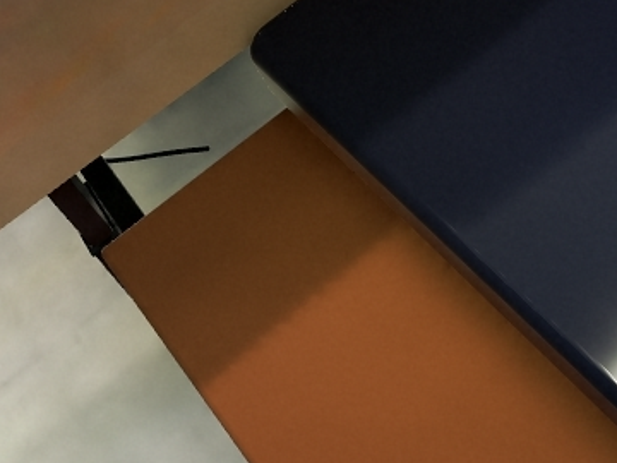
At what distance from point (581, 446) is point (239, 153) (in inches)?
14.53

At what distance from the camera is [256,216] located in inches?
36.86

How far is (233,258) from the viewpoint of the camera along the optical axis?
920 millimetres

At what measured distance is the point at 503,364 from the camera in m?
0.771

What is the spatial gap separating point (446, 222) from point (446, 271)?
0.055 m

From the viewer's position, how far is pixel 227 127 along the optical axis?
80.09 inches

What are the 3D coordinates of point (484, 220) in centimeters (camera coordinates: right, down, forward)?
(9.8, -0.6, 77.4)

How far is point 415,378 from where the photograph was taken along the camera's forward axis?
0.791m

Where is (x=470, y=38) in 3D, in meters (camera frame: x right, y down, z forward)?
(0.103, -0.122, 0.877)

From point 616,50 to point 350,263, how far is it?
0.684ft

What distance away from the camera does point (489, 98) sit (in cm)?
83.5

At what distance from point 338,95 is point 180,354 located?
19.2cm

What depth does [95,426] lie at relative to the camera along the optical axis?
176.5 cm

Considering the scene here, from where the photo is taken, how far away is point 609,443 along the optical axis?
0.710m

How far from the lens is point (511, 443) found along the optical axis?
736 millimetres

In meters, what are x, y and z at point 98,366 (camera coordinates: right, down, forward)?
(-0.269, 0.173, 1.831)
